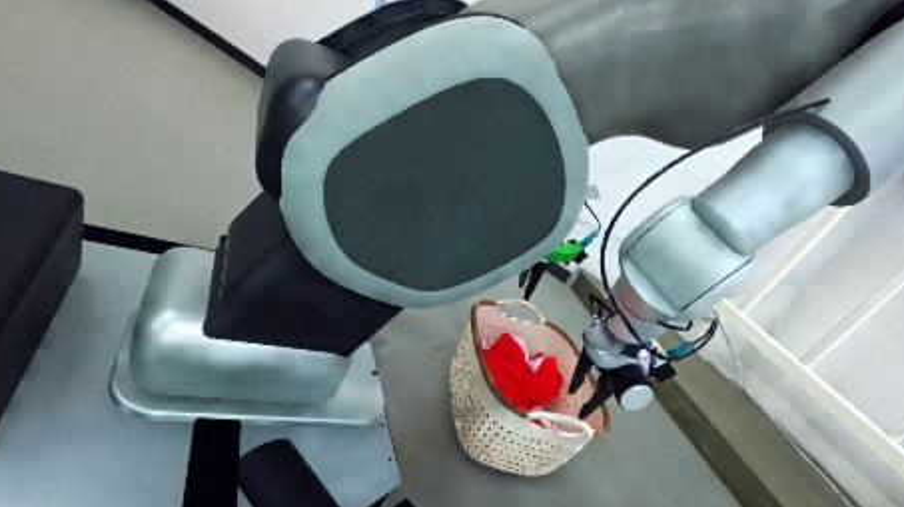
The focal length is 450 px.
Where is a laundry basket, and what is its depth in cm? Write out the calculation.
Position in the image: (485, 392)
Endpoints: (470, 310), (558, 466)
Span in the image = √((558 − 470)² + (466 − 310)²) = 179 px
True span ≈ 29.0 cm
Depth = focal length × true span ÷ span in the image = 450 × 29.0 ÷ 179 = 72.9 cm
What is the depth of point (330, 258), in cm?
35.5
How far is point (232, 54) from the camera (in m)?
1.928
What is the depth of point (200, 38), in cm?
194.7
